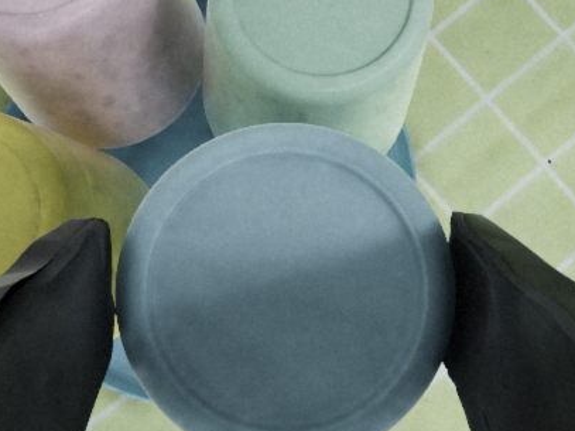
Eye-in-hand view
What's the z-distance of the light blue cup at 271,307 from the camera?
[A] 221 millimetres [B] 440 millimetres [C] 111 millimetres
C
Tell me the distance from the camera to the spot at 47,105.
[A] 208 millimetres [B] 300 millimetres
A
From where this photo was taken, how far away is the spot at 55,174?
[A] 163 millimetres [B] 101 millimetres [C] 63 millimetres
A
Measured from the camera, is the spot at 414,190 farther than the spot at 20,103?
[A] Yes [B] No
B
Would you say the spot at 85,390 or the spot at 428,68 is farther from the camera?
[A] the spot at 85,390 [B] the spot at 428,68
B
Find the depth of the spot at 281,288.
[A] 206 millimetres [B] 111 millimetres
B
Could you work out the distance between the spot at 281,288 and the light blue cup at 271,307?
3 millimetres.
